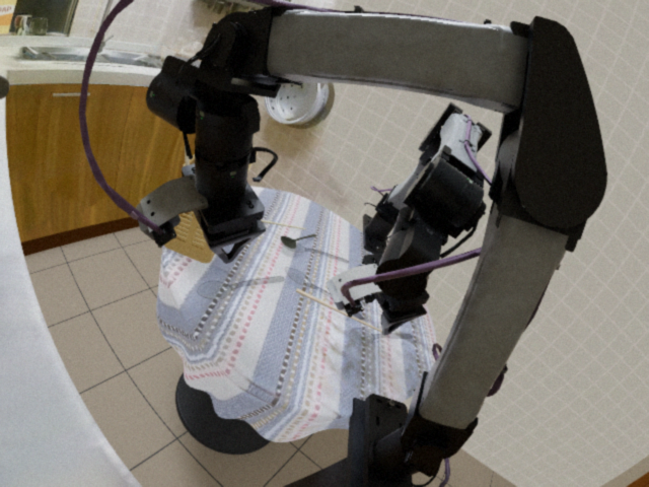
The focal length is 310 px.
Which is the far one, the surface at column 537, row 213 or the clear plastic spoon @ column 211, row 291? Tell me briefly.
I'd go with the clear plastic spoon @ column 211, row 291.
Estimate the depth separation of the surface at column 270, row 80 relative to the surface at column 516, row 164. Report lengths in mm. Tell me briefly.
It's 102mm farther away.
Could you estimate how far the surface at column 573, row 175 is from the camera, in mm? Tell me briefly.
I'd estimate 136mm.
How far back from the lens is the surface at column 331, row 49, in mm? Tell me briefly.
Roughly 189mm from the viewpoint.
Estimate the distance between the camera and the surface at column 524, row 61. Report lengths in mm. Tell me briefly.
The camera is 138mm from the surface at column 524, row 61.
